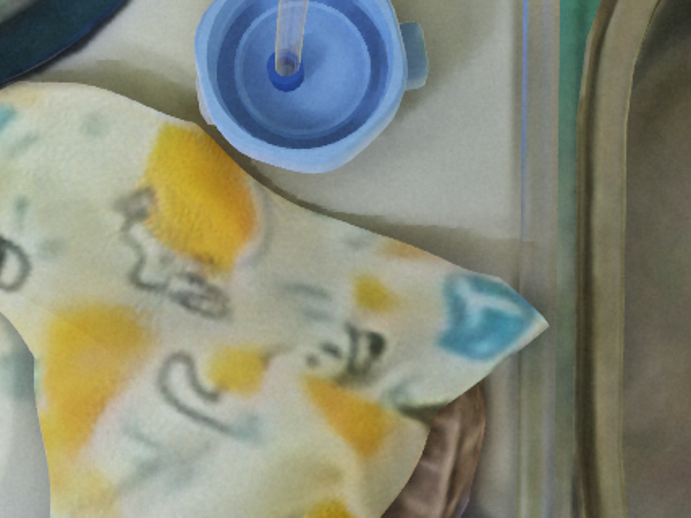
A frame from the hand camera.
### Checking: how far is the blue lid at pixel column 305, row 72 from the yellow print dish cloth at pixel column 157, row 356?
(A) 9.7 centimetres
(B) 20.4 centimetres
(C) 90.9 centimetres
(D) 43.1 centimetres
A

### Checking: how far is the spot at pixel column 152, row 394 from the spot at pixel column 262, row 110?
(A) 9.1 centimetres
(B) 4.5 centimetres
A

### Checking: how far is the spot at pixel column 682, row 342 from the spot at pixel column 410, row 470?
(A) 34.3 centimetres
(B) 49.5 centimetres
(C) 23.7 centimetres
C

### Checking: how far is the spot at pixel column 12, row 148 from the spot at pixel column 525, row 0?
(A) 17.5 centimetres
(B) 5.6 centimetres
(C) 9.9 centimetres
A

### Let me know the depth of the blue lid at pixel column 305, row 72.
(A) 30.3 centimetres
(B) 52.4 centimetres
A

